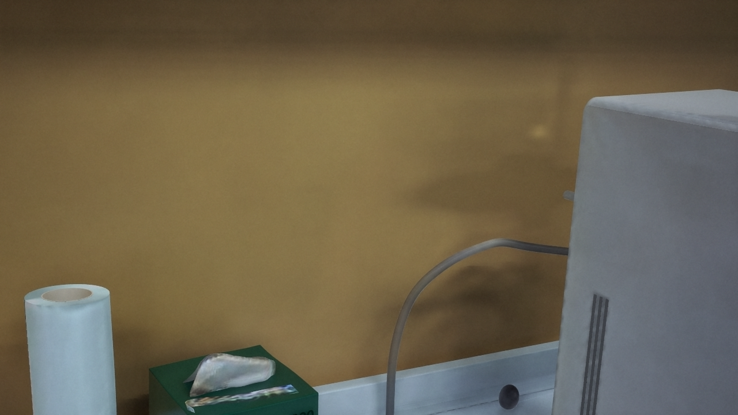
I'm wondering how far the hose at (396, 336) is from the white paper towel roll at (81, 322). A rough figure will do. 34 cm
Of the white paper towel roll at (81, 322) and the spot at (169, 122), which lies nearer to the camera? The white paper towel roll at (81, 322)
Depth estimate for the spot at (380, 297), please. A rough figure will do. 100 cm
distance camera the hose at (396, 336)
A rough figure will do. 95 cm
At what distance from the camera does the spot at (137, 369) appear? A rough figure will do. 89 cm
The spot at (89, 242) is how far from the camera? A rough figure will do. 84 cm
What distance is the spot at (21, 238) from the camera at? A rough figure will do. 81 cm
Which is further into the scene, the spot at (470, 381) or the spot at (170, 410)? The spot at (470, 381)
